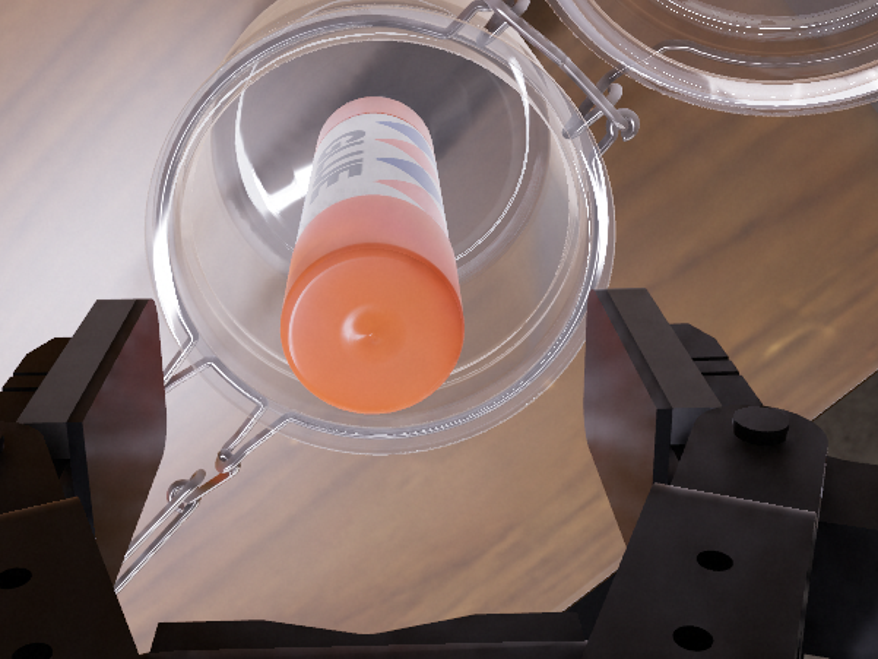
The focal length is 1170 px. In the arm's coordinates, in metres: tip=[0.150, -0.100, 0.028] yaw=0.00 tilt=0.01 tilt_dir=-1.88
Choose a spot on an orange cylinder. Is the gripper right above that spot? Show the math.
Orange cylinder: pixel (377, 322)
Spot straight below the gripper: (375, 319)
Gap right in the image ≈ 0.000 m
Gap up in the image ≈ -0.001 m
Image right, in the arm's axes = (cos(yaw), sin(yaw)) = (cos(0.00), sin(0.00)) = (1.000, 0.000)
Image up, in the arm's axes = (-sin(yaw), cos(yaw)) = (0.000, 1.000)
Move = gap right × image right + gap up × image up = 0.000 × (1.000, 0.000) + (-0.001) × (0.000, 1.000) = (0.000, -0.001) m
Goal = tip + move = (0.150, -0.100) + (0.000, -0.001) = (0.150, -0.101) m
Distance to move = √(0.000² + (-0.001)²) = 0.001 m
Lined up (within 0.02 m)? 0.001 < 0.02, so yes
